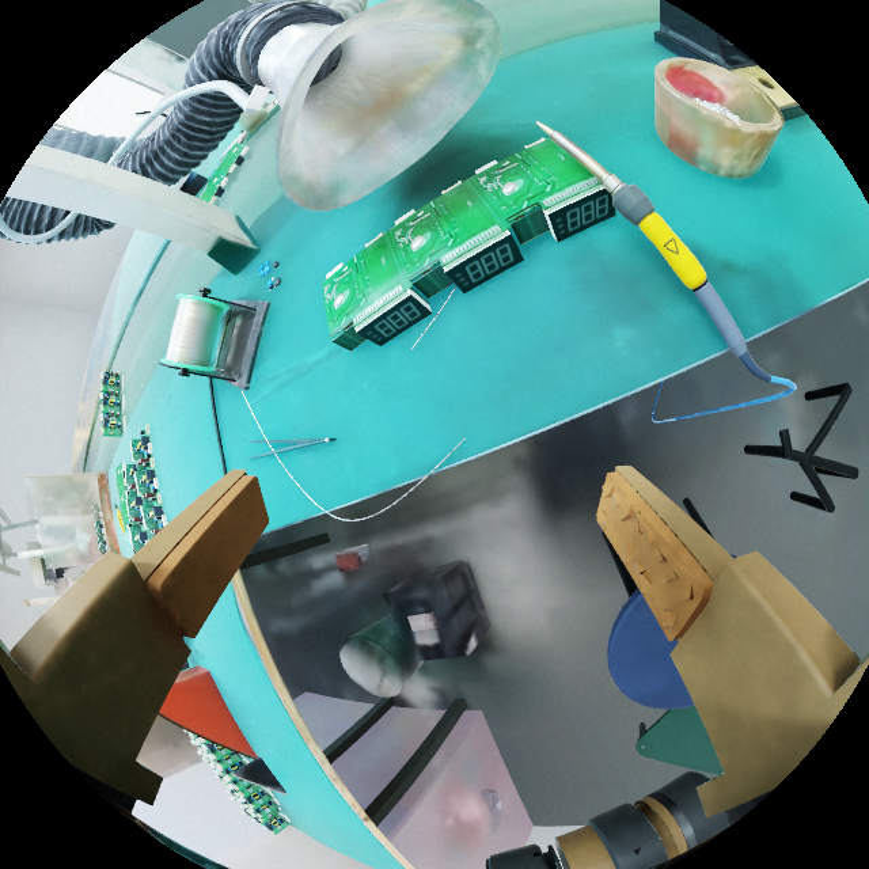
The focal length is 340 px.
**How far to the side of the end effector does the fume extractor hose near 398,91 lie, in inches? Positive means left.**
+1.1

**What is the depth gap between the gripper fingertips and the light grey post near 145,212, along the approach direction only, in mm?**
192

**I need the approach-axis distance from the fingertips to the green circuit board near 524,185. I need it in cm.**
15.2

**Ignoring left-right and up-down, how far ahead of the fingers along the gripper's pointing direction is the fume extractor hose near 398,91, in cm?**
18.4

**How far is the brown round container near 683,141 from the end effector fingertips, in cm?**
26.7

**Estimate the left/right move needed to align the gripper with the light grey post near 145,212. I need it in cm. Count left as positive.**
+27.6

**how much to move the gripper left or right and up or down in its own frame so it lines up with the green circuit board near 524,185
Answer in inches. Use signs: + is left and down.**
[-2.2, -4.7]

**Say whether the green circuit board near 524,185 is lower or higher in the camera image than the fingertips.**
higher

